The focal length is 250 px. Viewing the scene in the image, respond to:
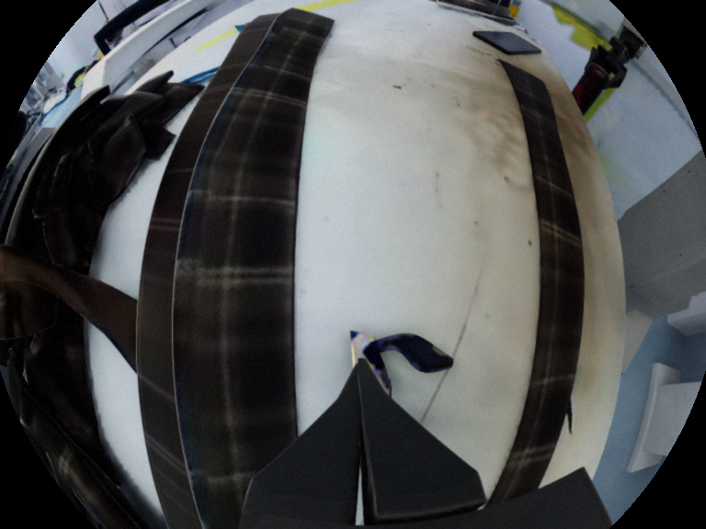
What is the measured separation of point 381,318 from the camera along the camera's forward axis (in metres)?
0.133

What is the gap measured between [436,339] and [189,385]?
0.130 metres

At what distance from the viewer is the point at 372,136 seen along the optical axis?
0.176 metres

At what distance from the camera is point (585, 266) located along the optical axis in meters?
0.139

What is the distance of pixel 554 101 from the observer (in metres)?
0.210

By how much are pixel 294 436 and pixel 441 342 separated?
0.094m

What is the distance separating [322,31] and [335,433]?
39.5cm

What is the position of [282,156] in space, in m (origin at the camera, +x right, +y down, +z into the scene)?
(-0.048, -0.074, 0.160)

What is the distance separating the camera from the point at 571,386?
0.363 ft

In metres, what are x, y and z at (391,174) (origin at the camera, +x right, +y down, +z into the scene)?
(0.026, -0.061, 0.163)

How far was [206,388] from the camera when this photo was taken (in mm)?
99

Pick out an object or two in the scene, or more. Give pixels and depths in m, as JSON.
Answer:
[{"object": "dark red bottle", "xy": [585, 103], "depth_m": 0.372}, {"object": "black phone", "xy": [511, 39], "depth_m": 0.265}, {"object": "dark tartan strap", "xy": [539, 415], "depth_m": 0.107}, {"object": "brown strap", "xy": [92, 298], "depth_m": 0.115}]

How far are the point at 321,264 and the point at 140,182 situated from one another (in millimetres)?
204

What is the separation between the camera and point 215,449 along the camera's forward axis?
89mm

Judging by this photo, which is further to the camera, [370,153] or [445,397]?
[370,153]

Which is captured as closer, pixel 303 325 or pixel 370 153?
pixel 303 325

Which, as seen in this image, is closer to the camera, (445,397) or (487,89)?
(445,397)

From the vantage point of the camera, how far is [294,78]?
0.627 feet
